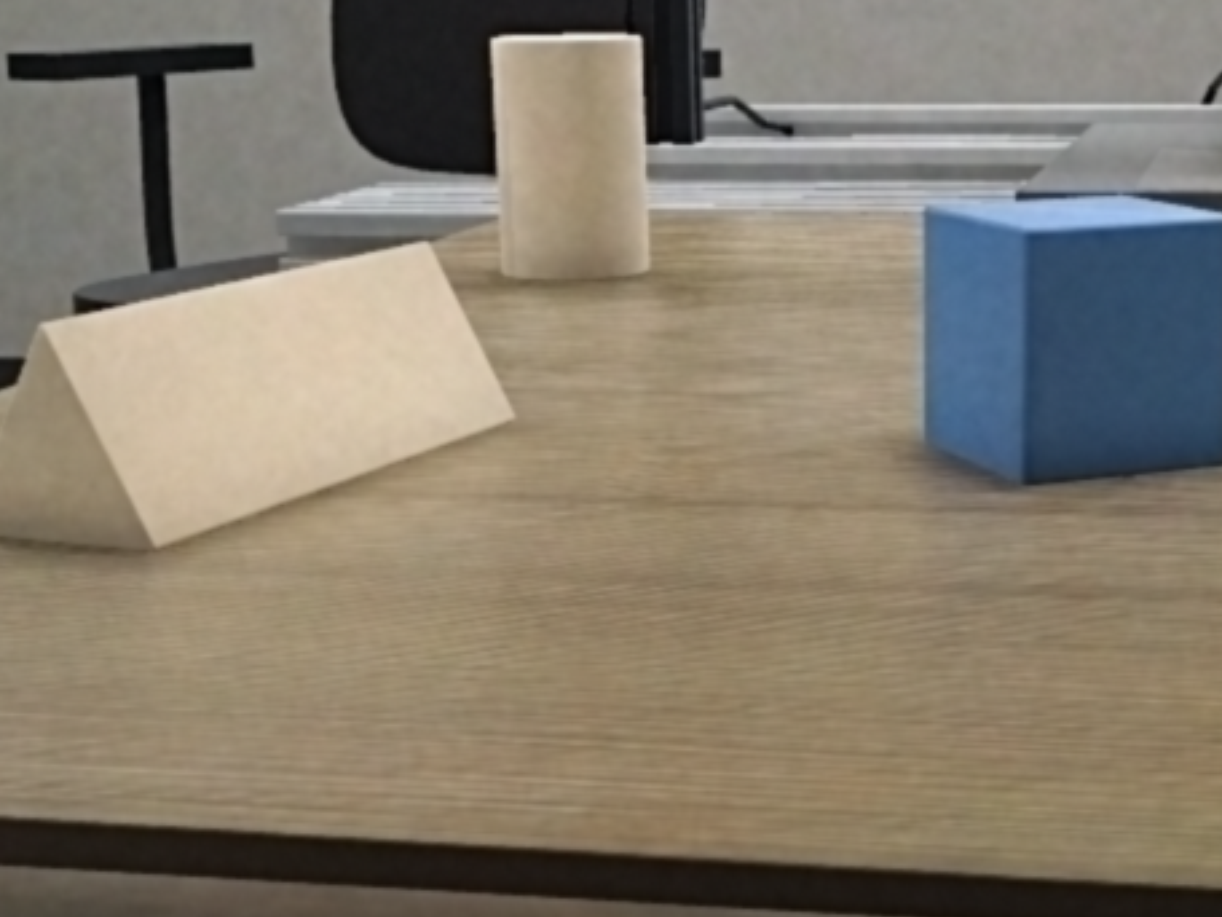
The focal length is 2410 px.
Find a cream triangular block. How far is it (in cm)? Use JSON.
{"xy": [76, 451], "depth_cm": 26.2}
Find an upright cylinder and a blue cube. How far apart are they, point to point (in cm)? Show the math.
Upright cylinder: pixel (566, 189), depth ≈ 46.6 cm
Blue cube: pixel (1070, 379), depth ≈ 28.8 cm
Difference in the image plane ≈ 9.6 cm
Depth difference = 46.6 - 28.8 = 17.8 cm
Distance = sqrt(difference in the image plane^2 + depth difference^2) = sqrt(9.6^2 + 17.8^2) = 20.2 cm
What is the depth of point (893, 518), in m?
0.274
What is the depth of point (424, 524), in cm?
27.4
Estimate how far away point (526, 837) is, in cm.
17.6
